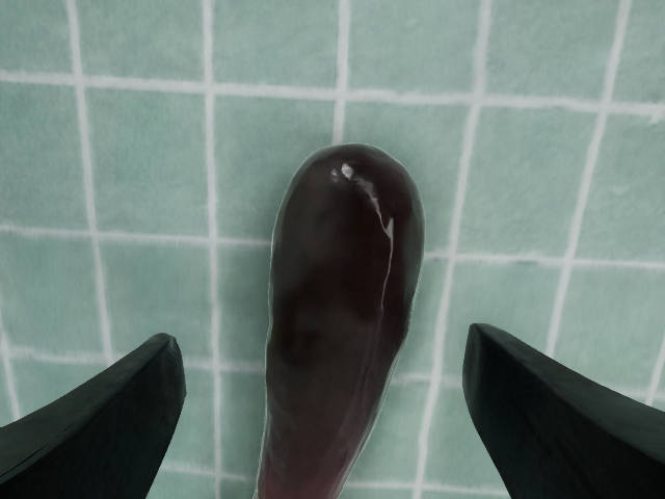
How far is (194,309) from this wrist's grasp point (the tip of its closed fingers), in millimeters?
54

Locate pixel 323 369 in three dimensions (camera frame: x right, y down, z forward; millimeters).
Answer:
(-2, 31, 104)

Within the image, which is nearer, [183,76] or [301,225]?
[301,225]

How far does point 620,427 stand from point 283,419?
0.081m

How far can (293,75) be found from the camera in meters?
0.119

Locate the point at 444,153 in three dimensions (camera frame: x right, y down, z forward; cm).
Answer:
(3.3, -2.9, 12.0)

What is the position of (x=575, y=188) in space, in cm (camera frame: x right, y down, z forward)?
(7.5, -1.9, 12.5)

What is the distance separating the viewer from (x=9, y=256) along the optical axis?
0.451 ft

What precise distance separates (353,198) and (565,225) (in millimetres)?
79

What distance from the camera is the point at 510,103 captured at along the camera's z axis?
115 mm

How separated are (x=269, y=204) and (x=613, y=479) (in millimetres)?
106

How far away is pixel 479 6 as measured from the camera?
10.9 centimetres

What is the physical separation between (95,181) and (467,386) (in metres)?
0.130

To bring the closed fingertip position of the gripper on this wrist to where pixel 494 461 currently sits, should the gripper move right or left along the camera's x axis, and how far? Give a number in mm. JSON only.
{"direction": "right", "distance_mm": 41}

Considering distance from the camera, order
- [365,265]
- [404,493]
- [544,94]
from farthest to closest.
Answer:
[404,493]
[544,94]
[365,265]

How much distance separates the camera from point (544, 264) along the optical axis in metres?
0.132

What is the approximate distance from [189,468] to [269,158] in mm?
125

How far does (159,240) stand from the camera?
133 mm

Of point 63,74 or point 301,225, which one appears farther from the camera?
point 63,74

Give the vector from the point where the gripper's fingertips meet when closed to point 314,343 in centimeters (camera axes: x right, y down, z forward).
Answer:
(-0.4, -0.8, -1.5)

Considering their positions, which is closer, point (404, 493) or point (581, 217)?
point (581, 217)

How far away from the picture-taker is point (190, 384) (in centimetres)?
15.0

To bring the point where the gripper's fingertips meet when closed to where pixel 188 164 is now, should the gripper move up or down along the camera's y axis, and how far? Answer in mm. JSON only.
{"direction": "up", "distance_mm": 59}

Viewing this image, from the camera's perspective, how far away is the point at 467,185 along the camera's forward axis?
0.123 m

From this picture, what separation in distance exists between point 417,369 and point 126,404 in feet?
0.311

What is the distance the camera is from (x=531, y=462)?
0.274 ft

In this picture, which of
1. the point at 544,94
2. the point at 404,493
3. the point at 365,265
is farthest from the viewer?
the point at 404,493
